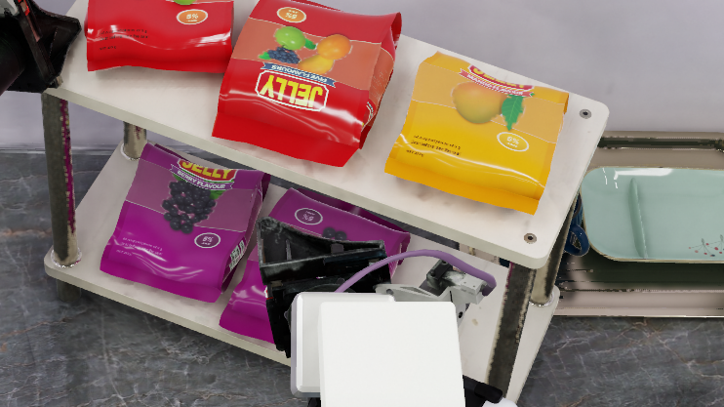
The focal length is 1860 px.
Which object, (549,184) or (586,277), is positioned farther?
(586,277)

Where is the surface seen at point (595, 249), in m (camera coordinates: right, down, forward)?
(0.253, 0.050, 2.012)

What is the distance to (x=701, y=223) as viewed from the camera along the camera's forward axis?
2.074 meters

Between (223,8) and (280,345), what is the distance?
1.093ft

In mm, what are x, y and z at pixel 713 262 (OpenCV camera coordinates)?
(381, 63, 2013)

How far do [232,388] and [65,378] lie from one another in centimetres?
17.0

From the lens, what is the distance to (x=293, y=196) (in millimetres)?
1915

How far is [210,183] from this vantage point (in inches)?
76.34

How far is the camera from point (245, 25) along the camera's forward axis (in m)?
1.672

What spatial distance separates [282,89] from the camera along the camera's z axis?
1621 millimetres

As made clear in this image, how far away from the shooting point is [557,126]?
1.617 m

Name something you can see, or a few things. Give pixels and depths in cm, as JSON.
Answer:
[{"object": "red candy bag", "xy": [340, 82], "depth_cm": 162.6}, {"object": "purple candy bag", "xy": [203, 217], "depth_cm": 191.0}]

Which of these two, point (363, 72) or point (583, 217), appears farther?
point (583, 217)

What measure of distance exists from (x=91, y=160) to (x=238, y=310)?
326 mm

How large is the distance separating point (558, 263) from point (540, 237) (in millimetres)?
264

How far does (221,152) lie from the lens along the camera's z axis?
5.424ft

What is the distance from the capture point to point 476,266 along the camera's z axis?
6.365 feet

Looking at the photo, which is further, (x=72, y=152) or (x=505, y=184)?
(x=72, y=152)
